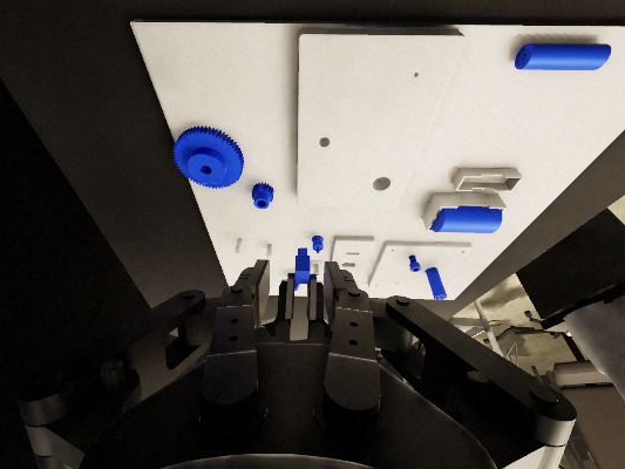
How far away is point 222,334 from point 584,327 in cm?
66.7

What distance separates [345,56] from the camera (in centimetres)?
18.2

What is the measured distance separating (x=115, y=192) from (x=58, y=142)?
0.220ft

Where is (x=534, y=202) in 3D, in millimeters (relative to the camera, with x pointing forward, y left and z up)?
(310, -235, 35)

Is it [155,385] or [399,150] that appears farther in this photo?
[399,150]

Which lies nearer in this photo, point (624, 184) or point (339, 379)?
point (339, 379)

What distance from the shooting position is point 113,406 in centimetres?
6.6

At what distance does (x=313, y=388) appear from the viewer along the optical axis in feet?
0.23

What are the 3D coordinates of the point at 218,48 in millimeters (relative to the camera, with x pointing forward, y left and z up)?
(186, 66, 130)

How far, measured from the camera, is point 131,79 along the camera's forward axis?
204 mm

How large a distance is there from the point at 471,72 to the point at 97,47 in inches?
10.68

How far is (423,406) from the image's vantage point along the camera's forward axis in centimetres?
6.6

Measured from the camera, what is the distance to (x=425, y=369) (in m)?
0.10

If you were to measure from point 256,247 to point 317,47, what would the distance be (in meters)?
0.25

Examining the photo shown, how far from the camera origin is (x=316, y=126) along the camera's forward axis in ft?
0.72

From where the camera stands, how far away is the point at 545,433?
6.5cm

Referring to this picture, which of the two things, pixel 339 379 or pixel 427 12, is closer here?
pixel 339 379
